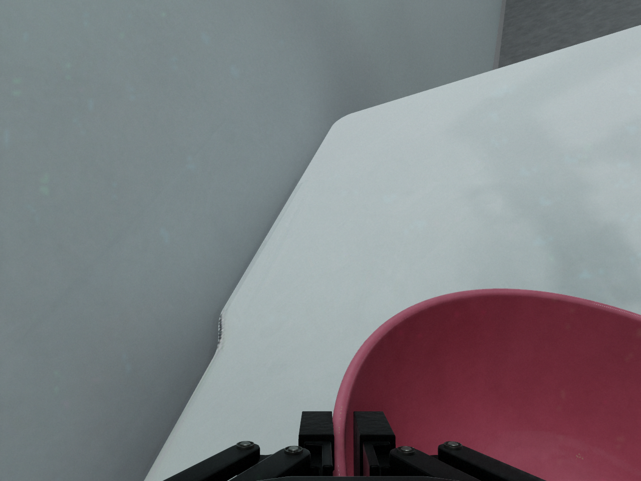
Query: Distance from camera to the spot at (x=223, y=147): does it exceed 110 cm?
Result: no
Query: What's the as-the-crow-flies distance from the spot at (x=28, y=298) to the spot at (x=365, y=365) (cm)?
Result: 27 cm
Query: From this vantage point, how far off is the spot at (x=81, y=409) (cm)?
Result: 33 cm
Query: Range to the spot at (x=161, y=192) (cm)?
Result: 41 cm
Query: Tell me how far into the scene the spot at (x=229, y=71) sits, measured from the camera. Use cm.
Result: 52 cm
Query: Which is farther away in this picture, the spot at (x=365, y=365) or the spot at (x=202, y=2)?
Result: the spot at (x=202, y=2)
